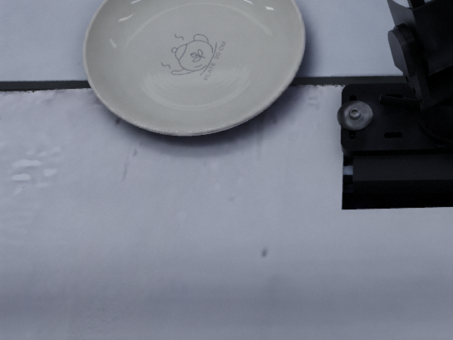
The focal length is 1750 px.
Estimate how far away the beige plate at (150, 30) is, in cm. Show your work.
Real span ≈ 19.9 cm
Edge pixels: (83, 46), (305, 46)
Apparent span = 305 − 83 = 222 px
Depth = focal length × real span ÷ apparent span = 1750 × 19.9 ÷ 222 = 156.9 cm
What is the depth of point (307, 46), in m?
1.590
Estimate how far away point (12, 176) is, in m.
1.509
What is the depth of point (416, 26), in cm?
140.6
